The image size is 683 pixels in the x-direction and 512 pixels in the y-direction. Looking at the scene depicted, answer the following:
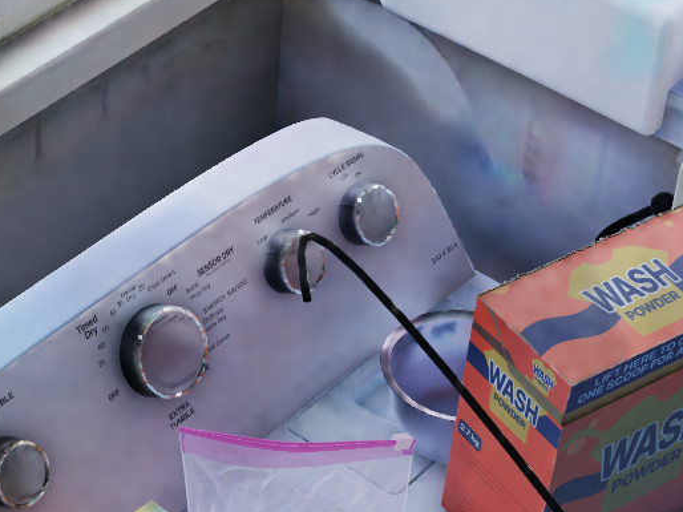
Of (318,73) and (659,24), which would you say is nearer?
(659,24)

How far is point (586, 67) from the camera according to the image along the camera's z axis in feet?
5.736

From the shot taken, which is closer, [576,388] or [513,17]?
[576,388]

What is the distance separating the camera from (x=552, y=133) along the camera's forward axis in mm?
1879

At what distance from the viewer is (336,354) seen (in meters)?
1.689

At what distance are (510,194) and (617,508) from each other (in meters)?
0.476

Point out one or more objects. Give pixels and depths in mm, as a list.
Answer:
- washing powder box (619,382): 1428 mm
- dryer knob (7,474): 1431 mm

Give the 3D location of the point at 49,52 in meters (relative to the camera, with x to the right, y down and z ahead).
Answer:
(-0.239, -0.167, 1.727)

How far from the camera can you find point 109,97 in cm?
185.3

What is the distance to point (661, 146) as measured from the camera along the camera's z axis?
1.806 m

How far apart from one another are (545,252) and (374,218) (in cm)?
32.2

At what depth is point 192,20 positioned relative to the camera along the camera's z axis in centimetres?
190.4

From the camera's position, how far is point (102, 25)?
1.761m

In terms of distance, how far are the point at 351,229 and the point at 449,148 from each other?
32.0 centimetres

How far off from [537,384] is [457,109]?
0.562m

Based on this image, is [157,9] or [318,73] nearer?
[157,9]

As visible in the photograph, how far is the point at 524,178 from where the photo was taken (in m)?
1.928

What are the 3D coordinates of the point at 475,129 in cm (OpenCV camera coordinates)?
(12.3, -11.6, 193.7)
